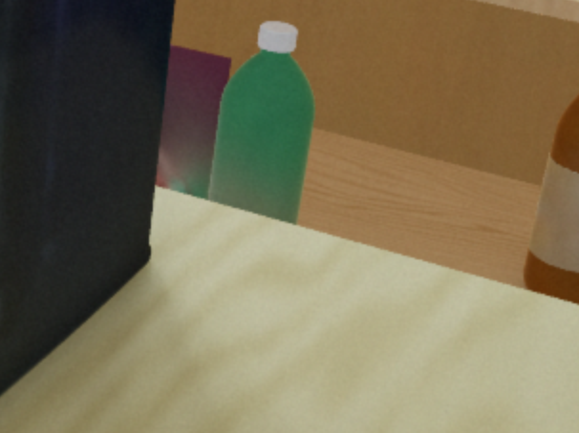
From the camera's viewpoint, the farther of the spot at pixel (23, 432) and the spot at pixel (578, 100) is the spot at pixel (578, 100).
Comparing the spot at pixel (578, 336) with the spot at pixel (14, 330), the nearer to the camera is the spot at pixel (14, 330).
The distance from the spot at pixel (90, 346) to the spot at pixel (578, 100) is 36.2 inches.
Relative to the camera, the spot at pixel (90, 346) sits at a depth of 11.2 inches.
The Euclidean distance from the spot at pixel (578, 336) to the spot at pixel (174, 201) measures 4.3 inches.
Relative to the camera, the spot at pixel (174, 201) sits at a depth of 13.9 inches.
